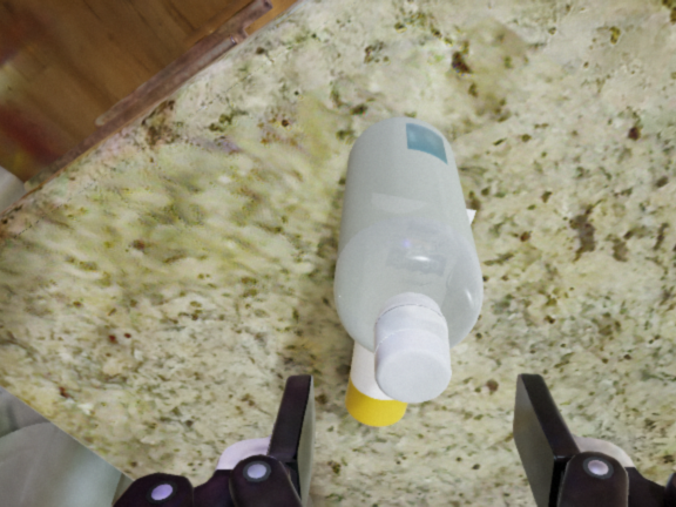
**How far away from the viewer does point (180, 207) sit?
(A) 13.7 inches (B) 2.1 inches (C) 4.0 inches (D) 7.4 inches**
A

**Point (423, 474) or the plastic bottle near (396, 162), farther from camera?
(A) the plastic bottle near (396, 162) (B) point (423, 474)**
B

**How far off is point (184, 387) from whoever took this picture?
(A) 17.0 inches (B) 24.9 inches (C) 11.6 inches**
A

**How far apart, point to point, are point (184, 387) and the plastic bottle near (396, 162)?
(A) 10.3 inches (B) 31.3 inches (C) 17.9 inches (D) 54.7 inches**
A

